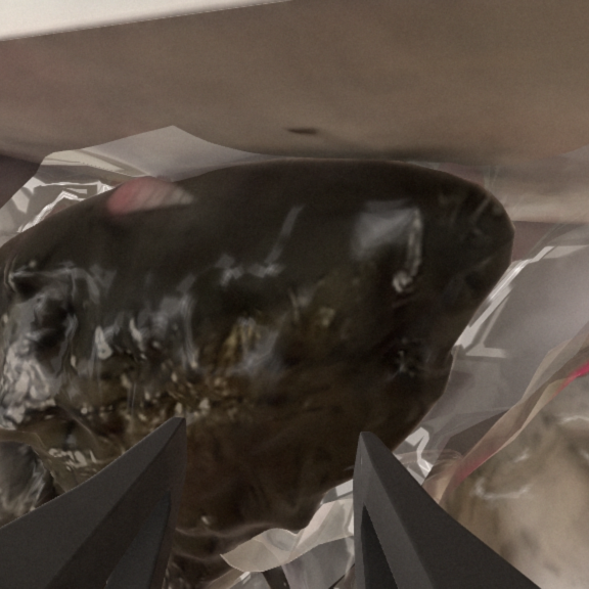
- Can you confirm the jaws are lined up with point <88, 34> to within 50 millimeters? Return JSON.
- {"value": false}
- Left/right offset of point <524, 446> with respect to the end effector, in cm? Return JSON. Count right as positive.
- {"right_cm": 8.5}
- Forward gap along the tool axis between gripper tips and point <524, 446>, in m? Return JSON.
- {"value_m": 0.061}
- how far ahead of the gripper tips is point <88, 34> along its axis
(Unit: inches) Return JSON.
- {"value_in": 0.9}
